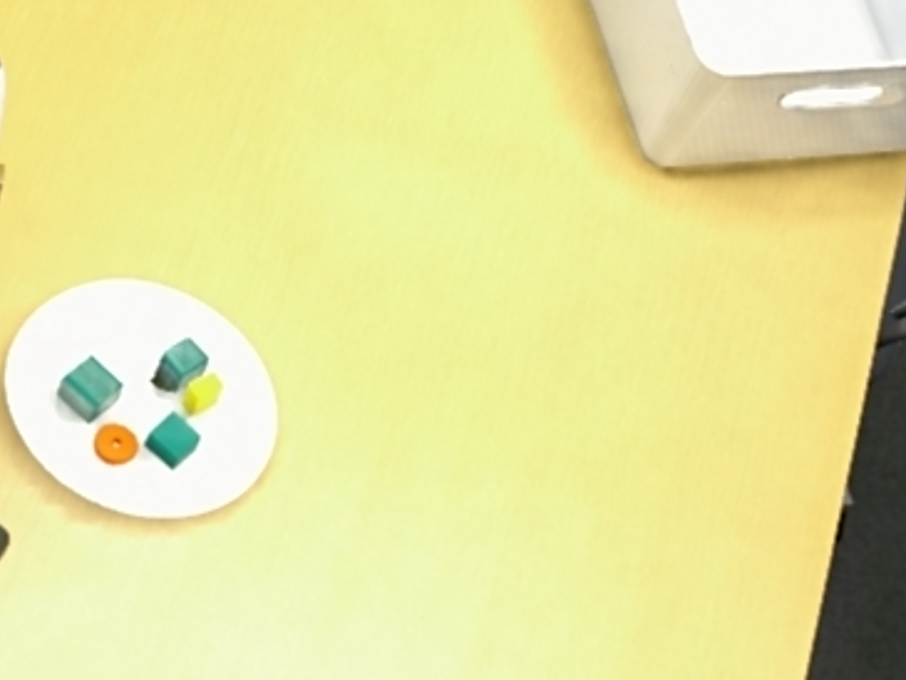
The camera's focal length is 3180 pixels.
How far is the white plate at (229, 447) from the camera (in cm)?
268.5
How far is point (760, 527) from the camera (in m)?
2.716
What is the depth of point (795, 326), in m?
2.830
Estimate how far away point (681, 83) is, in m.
2.788
